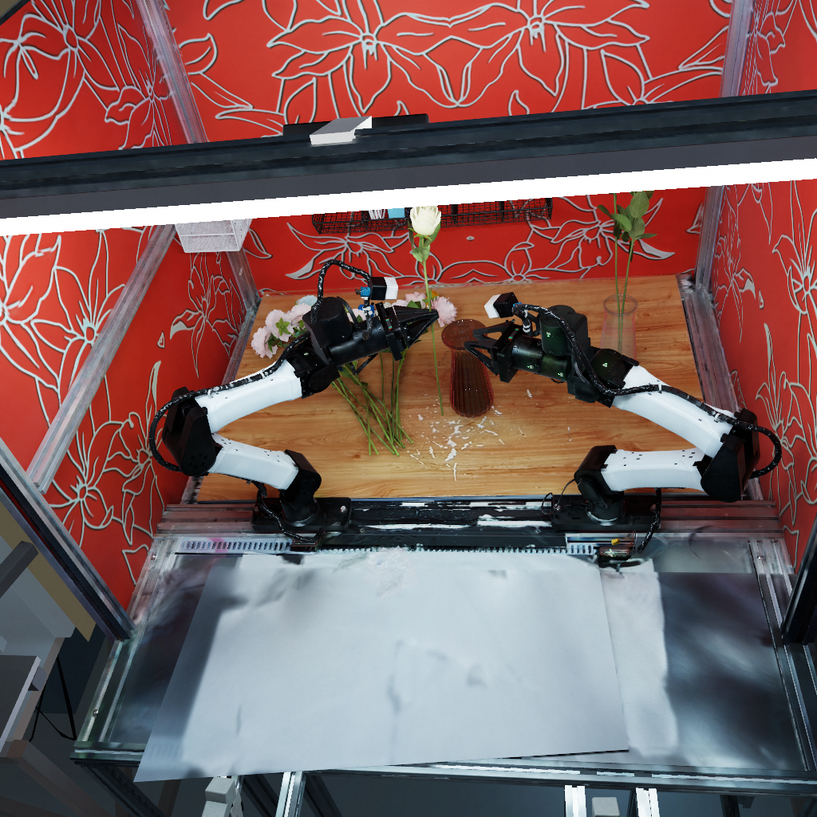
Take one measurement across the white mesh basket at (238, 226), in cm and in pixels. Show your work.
Physical size ≈ 14.7 cm
Edges: (179, 239), (246, 234)
Size in the image = √((246 - 179)² + (239 - 234)²) = 67 px
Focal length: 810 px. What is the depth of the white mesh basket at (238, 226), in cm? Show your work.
Depth = focal length · physical size / size in the image = 810 · 14.7 / 67 = 177.7 cm
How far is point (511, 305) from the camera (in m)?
1.339
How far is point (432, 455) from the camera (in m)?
1.760
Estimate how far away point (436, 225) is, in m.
1.319
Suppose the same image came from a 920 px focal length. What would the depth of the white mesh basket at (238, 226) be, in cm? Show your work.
Depth = focal length · physical size / size in the image = 920 · 14.7 / 67 = 201.9 cm
